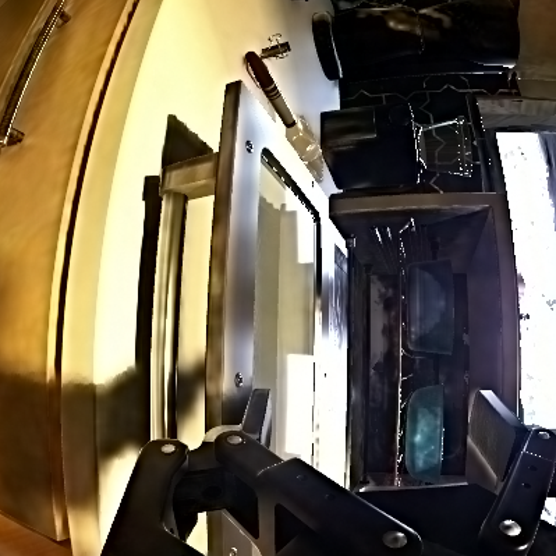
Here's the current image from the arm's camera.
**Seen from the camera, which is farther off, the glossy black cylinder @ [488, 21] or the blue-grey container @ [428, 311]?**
the glossy black cylinder

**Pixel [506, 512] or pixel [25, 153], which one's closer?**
pixel [506, 512]

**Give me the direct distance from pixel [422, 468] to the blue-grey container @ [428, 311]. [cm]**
16.1 cm

